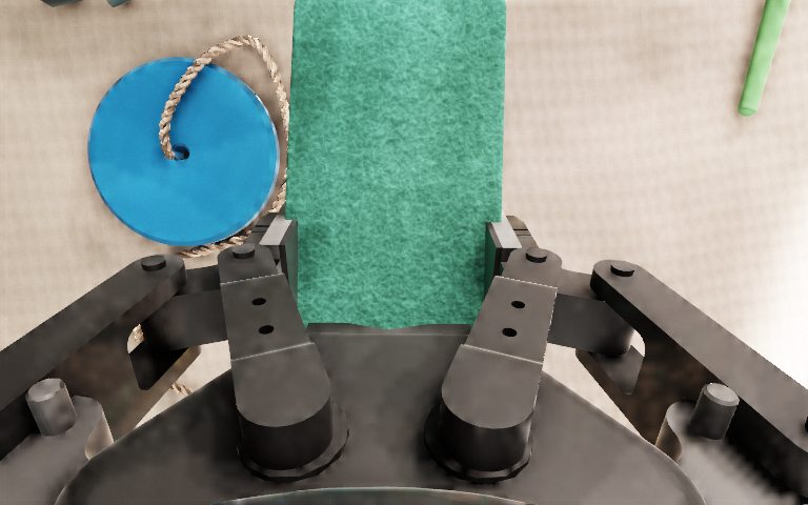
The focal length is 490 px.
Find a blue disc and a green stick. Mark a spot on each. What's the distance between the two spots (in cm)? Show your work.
Blue disc: pixel (158, 210), depth ~ 27.5 cm
Green stick: pixel (762, 63), depth ~ 28.2 cm
Gap across the image ~ 35.5 cm
Depth gap = 28.2 - 27.5 = 0.7 cm
Total distance = sqrt(gap across the image**2 + depth gap**2) = sqrt(35.5**2 + 0.7**2) = 35.5 cm
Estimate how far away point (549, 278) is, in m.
0.107
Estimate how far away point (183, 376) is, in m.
0.297
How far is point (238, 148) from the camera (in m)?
0.274
